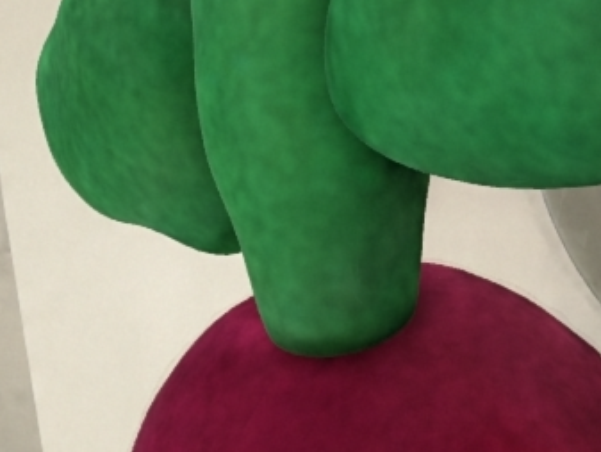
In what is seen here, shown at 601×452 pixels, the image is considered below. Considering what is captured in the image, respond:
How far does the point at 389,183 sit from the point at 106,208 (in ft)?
0.139

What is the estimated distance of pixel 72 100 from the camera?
0.143 m

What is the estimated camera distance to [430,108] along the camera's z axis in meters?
0.104

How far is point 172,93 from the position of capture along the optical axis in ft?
0.439

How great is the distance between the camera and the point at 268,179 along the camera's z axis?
11.6 cm

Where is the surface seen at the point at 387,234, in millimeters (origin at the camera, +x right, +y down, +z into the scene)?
(7, 1, 117)

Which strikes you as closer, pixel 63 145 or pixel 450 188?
pixel 63 145

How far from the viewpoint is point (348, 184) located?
0.115 metres

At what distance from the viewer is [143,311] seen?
0.298 m

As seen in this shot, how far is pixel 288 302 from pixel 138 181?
3.0cm

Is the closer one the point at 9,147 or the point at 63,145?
the point at 63,145

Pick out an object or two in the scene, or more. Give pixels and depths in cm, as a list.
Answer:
- plush beet (305, 142): 11.4 cm

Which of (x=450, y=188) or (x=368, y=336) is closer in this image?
(x=368, y=336)

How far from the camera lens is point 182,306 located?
295 mm

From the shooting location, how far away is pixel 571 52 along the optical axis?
3.69 inches

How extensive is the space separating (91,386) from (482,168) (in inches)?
8.46

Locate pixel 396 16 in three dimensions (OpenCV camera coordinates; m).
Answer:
(0.007, -0.015, 0.102)
